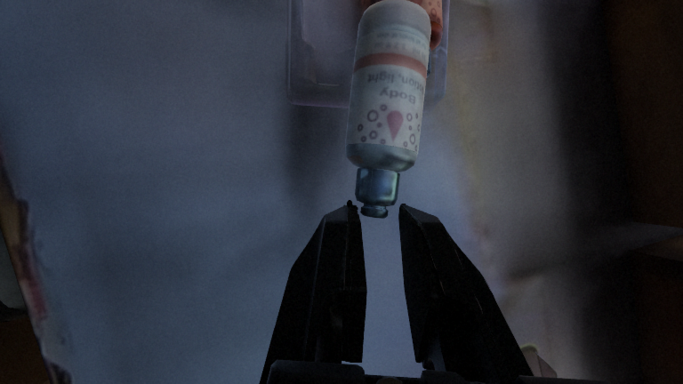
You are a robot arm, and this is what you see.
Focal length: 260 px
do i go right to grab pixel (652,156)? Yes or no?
Yes

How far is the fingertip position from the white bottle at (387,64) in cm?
5cm

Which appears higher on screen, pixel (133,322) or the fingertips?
The fingertips

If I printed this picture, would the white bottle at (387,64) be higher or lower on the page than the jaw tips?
Higher

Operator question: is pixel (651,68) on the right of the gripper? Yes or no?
Yes

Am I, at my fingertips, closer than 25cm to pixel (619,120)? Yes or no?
Yes

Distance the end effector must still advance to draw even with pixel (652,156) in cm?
7cm

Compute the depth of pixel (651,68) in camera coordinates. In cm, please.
15cm

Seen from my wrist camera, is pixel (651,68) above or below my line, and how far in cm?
Up: 5cm

